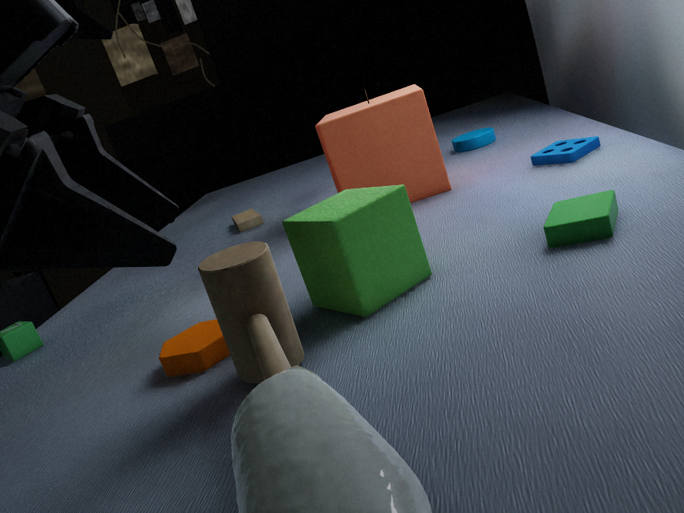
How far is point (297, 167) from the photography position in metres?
1.114

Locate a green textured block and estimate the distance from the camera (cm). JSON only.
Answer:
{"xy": [355, 256], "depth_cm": 35.8}

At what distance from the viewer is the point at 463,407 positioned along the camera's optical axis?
24.9cm

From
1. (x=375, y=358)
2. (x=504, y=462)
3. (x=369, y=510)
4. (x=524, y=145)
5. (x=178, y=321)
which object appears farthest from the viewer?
(x=524, y=145)

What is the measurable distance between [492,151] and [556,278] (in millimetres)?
383

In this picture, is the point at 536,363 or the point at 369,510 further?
the point at 536,363

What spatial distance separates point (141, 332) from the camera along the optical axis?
1.600ft

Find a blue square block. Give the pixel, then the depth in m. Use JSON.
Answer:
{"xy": [554, 151], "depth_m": 0.554}

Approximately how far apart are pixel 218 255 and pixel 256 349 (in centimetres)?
7.1

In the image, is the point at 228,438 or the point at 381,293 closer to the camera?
the point at 228,438

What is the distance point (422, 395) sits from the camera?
0.268 metres

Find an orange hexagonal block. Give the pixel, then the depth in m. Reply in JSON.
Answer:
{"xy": [210, 346], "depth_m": 0.371}

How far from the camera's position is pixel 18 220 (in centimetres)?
25.5

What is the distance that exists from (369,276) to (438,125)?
27.73 inches

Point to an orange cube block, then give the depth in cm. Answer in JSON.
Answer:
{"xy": [374, 156], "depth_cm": 57.7}

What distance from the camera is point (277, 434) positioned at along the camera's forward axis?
18.0 centimetres

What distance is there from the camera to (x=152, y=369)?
0.402 m

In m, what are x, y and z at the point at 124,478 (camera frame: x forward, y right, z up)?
(0.284, -0.100, -0.102)

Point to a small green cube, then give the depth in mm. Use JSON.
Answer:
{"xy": [26, 338], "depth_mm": 534}

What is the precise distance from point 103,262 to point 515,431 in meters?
0.184

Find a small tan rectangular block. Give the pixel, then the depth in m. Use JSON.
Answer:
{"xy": [240, 222], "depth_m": 0.724}

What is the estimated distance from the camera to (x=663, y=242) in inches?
13.03

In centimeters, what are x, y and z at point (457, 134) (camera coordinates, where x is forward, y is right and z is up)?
(87.2, 16.2, 17.1)
